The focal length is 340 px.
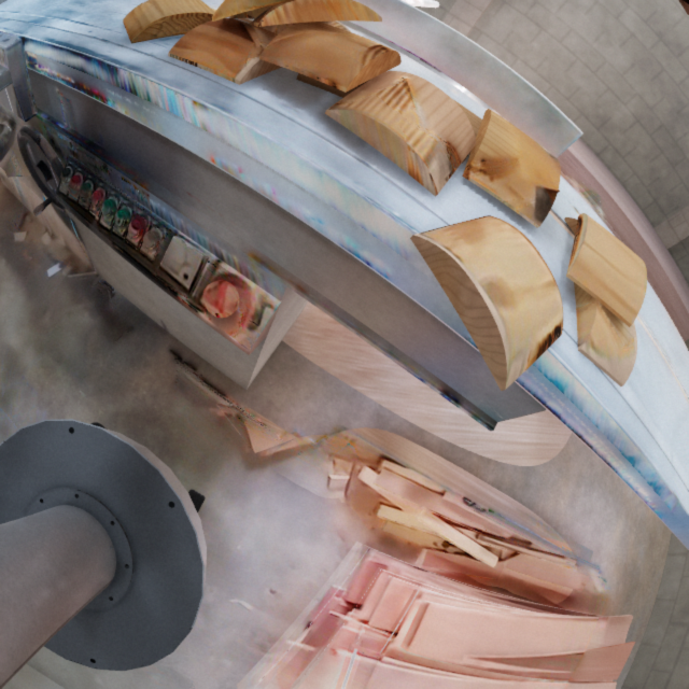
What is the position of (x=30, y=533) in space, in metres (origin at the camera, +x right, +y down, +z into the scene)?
(-0.411, 0.248, 0.263)

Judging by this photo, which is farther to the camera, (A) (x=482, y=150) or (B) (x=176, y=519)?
(B) (x=176, y=519)

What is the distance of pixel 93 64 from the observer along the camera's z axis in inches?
8.31

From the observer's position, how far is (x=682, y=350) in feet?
1.501

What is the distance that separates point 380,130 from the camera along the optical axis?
241mm

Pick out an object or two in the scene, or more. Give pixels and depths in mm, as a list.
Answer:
- wooden block [387,103]: 241 mm

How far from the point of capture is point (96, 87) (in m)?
0.245

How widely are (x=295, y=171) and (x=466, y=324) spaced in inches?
6.98

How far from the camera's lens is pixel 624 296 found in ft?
0.860

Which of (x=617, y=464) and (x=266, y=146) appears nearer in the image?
(x=266, y=146)

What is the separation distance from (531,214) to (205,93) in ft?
1.097

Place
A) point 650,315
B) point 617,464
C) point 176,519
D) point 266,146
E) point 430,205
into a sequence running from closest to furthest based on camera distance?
point 266,146 → point 430,205 → point 617,464 → point 650,315 → point 176,519

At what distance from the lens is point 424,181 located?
264 mm

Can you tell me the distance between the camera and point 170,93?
223mm

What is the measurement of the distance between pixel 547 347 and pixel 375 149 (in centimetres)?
22.6

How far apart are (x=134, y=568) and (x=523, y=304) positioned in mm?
731

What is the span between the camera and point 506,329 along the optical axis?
0.212 meters

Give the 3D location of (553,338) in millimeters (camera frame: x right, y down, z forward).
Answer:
(180, -5, 257)
